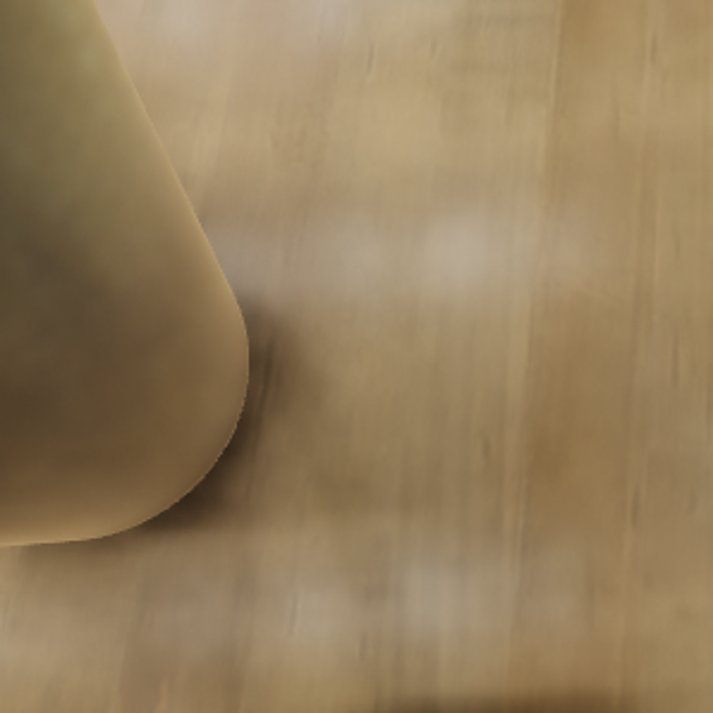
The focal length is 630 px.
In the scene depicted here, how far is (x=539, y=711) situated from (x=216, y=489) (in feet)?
0.265

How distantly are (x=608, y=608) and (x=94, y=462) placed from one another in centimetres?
10.1

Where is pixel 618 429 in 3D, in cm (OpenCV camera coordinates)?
(5.7, 1.6, 13.1)

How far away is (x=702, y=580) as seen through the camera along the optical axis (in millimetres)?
120

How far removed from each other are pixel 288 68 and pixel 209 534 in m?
0.115

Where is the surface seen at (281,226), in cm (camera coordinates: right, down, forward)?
(-1.7, -2.9, 15.3)

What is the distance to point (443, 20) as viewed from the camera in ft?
0.550

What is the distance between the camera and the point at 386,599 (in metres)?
0.124

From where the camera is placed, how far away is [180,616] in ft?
0.415

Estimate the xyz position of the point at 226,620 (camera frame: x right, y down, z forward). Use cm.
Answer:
(-2.7, 5.5, 12.5)

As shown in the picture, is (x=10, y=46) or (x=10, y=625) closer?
(x=10, y=46)

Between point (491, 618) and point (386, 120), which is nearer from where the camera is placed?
point (491, 618)

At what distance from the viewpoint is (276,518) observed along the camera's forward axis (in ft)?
0.431

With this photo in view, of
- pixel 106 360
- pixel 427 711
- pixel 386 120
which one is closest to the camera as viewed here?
pixel 106 360

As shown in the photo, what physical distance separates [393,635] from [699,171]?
0.418 feet

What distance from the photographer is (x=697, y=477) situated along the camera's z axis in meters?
0.127

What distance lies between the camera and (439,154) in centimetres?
15.6

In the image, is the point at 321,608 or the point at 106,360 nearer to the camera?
the point at 106,360

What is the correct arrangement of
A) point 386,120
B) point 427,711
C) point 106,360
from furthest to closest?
1. point 386,120
2. point 427,711
3. point 106,360

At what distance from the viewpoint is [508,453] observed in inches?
5.18

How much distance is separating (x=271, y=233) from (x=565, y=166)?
2.81 inches

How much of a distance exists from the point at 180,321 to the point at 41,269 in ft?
0.110

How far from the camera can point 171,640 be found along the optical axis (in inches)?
4.93
